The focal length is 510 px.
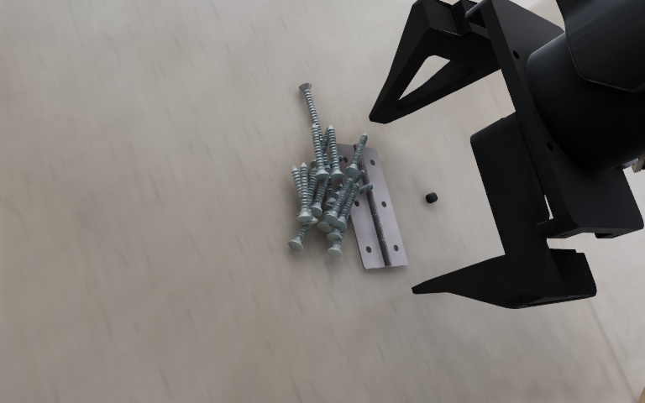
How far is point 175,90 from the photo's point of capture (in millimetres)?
231

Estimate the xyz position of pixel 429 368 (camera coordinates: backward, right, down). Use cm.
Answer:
(-26.4, 5.5, 8.7)

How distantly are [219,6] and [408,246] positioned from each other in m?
0.166

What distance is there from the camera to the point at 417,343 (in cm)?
26.6

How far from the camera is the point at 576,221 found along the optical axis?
0.178m

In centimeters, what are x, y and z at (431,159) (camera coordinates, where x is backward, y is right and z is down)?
(-33.8, 7.2, -2.8)

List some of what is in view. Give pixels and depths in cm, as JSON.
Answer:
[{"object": "gray screw", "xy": [312, 114], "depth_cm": 27.6}]

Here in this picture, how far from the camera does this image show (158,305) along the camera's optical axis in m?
0.190

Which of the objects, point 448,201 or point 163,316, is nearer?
point 163,316

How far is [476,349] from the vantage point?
0.293 meters

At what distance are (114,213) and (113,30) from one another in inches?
3.38

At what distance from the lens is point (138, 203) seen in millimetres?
200

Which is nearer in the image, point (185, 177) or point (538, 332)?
point (185, 177)

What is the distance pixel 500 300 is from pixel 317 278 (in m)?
0.084

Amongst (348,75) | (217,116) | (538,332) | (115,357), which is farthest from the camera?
(538,332)

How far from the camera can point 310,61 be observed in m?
0.298

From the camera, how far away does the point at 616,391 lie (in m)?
0.373

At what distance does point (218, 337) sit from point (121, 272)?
45 mm
